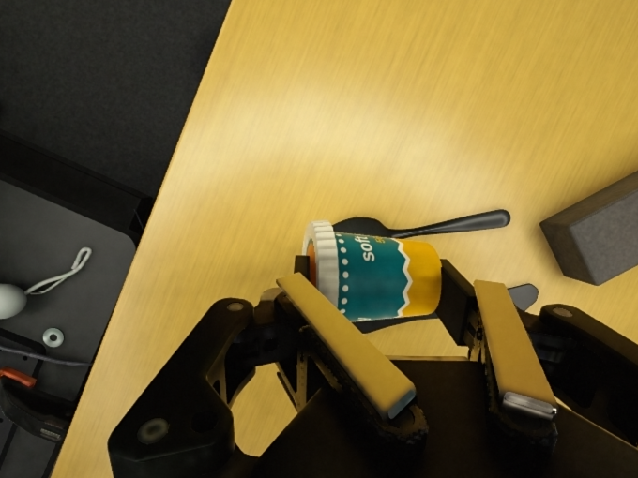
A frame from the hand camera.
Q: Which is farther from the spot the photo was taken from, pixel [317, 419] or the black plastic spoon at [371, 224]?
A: the black plastic spoon at [371, 224]
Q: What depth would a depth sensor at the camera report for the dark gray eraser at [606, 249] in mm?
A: approx. 250 mm
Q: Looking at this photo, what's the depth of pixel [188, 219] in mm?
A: approx. 262 mm
